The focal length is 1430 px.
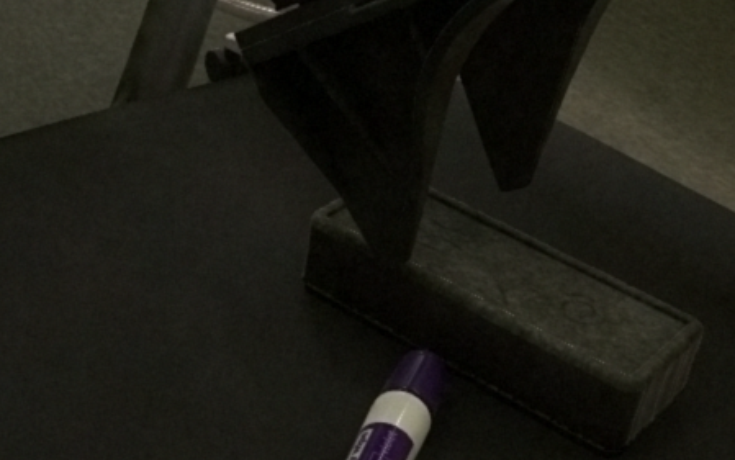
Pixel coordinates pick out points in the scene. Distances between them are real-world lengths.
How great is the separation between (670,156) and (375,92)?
1827 mm

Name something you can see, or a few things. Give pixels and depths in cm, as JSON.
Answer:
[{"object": "black whiteboard eraser", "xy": [603, 339], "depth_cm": 43.4}]

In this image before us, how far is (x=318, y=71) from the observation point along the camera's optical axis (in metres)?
0.412

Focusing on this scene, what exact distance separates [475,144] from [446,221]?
116mm

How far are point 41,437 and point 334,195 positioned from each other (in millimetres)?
167

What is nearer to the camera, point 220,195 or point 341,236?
point 341,236

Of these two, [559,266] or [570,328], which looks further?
[559,266]

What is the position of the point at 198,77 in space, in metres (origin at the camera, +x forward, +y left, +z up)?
(2.290, 0.270, 0.244)

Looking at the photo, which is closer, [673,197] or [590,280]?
[590,280]

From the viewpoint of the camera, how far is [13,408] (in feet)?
1.397

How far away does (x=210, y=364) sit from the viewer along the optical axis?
452 mm

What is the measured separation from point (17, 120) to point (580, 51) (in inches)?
69.58

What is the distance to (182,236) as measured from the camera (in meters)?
0.506

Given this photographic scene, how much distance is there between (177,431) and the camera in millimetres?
425

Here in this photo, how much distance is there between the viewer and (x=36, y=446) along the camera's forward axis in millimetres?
413

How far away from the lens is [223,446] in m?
0.422

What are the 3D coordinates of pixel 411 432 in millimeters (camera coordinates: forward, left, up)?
(411, -13, -58)

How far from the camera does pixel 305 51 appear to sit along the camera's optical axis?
0.409 meters
